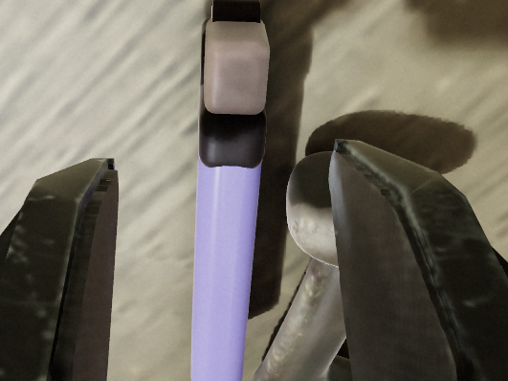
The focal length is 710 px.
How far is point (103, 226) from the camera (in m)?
0.08
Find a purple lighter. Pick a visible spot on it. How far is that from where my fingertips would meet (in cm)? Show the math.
Where the fingertips would meet: at (221, 167), depth ≈ 10.6 cm
Purple lighter: at (218, 241), depth ≈ 12.7 cm
Forward = object depth - fingertip depth = 12.7 - 10.6 = 2.1 cm
Right of the fingertips ≈ 0.1 cm
Down from the fingertips ≈ 1.4 cm
Straight-line distance = √(forward² + right² + down²) = √(2.1² + 0.1² + 1.4²) = 2.5 cm
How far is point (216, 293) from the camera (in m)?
0.13
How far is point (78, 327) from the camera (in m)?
0.06
